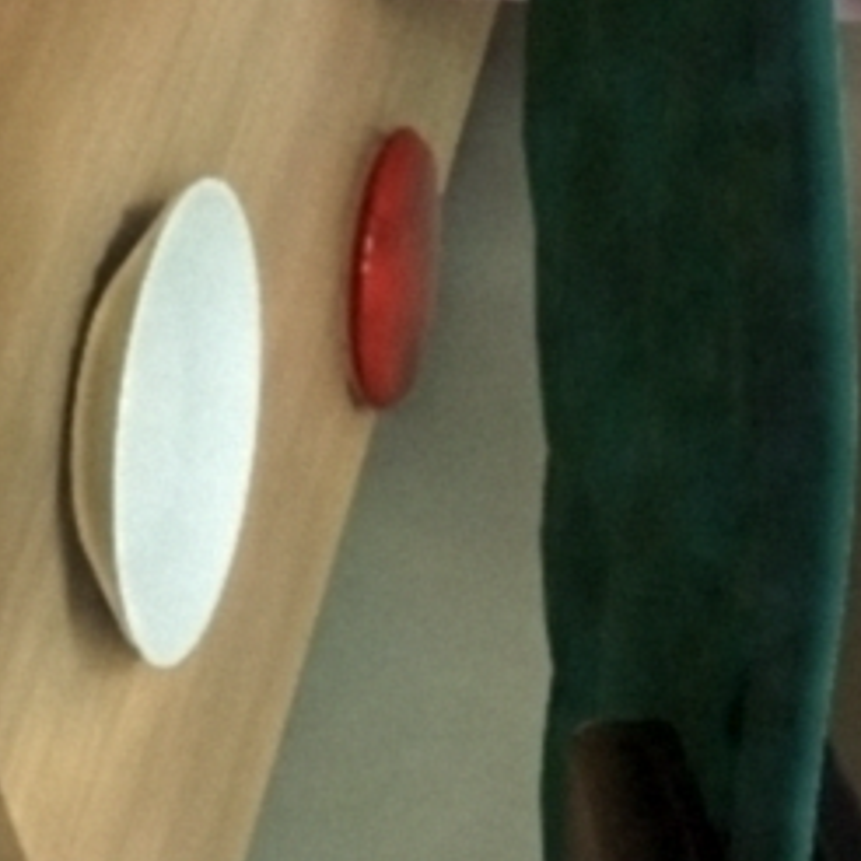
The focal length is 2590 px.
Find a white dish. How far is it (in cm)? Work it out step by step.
Location: (169, 470)
Edges: (166, 206), (166, 665)
Size in the image = 665 - 206 = 459 px
Actual size: about 8.9 cm
Depth = focal length * actual size / size in the image = 2590 * 8.9 / 459 = 50.2 cm
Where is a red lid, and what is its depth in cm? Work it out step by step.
Location: (383, 246)
Edges: (378, 409), (406, 126)
Size in the image = sqrt((406 - 378)^2 + (409 - 126)^2) = 284 px
Actual size: about 7.4 cm
Depth = focal length * actual size / size in the image = 2590 * 7.4 / 284 = 67.5 cm
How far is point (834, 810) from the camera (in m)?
0.151
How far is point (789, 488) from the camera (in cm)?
13.5
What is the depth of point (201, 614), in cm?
52.4
